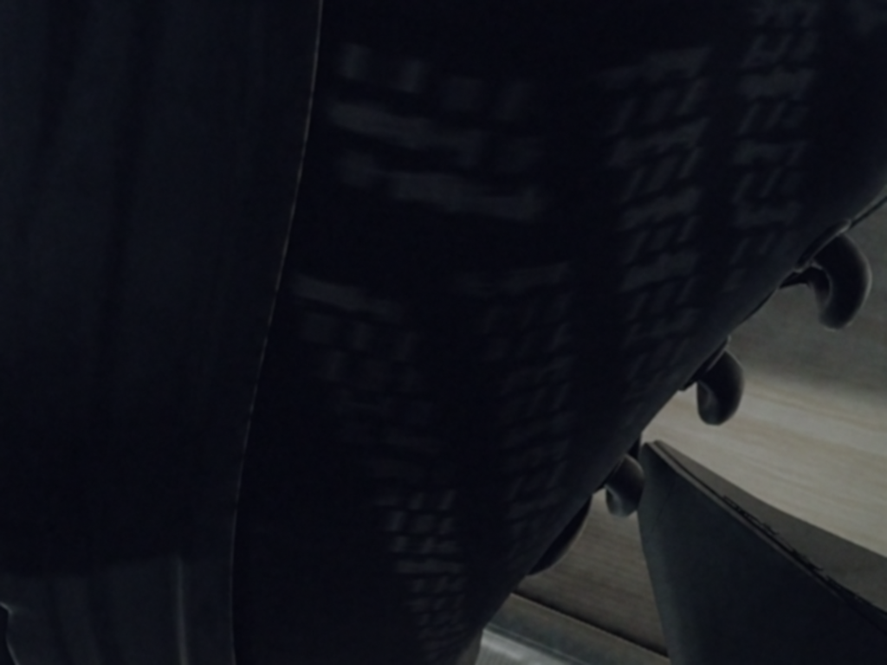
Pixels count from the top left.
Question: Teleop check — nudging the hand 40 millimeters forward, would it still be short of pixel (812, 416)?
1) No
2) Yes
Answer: 1) No

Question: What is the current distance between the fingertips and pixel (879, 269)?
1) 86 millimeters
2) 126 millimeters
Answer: 1) 86 millimeters

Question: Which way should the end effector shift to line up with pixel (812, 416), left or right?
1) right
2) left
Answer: 1) right

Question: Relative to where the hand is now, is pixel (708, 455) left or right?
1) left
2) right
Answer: 2) right

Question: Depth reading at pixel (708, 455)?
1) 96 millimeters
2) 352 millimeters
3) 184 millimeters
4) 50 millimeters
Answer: 3) 184 millimeters

